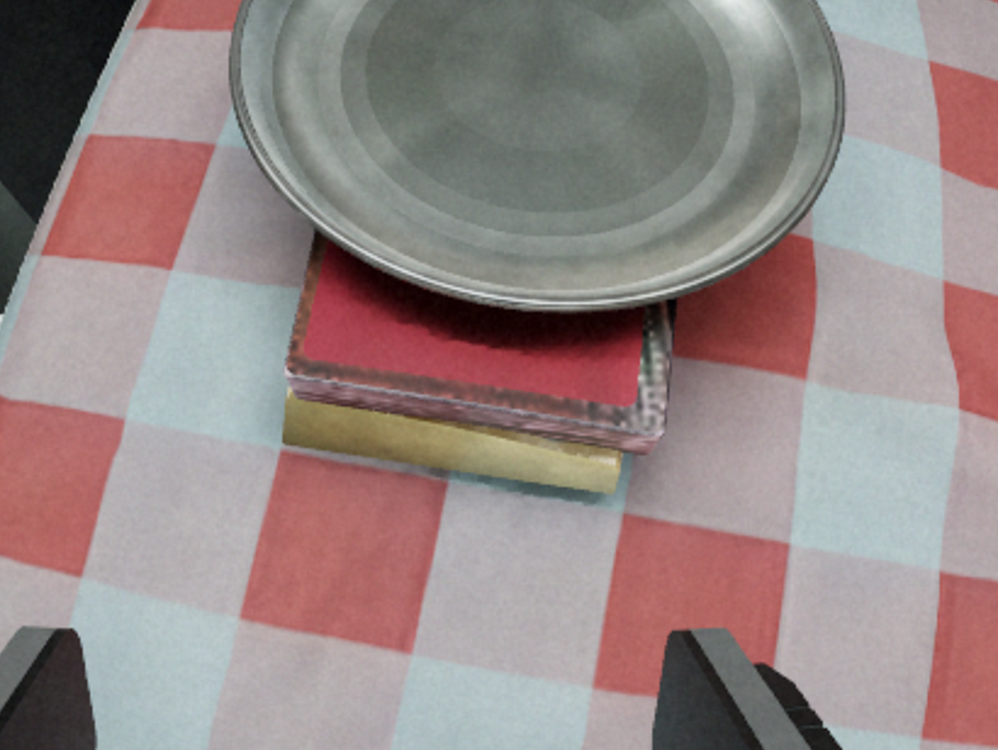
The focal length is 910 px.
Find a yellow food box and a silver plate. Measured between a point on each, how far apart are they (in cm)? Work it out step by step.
Yellow food box: pixel (531, 456), depth ≈ 18.9 cm
Silver plate: pixel (507, 81), depth ≈ 19.6 cm
Offset in the image plane ≈ 8.6 cm
Depth offset = 19.6 − 18.9 = 0.7 cm
Total distance = √(offset in the image plane² + depth offset²) = √(8.6² + 0.7²) = 8.6 cm
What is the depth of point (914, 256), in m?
0.21
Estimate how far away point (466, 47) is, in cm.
20.0
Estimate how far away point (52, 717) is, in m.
0.10
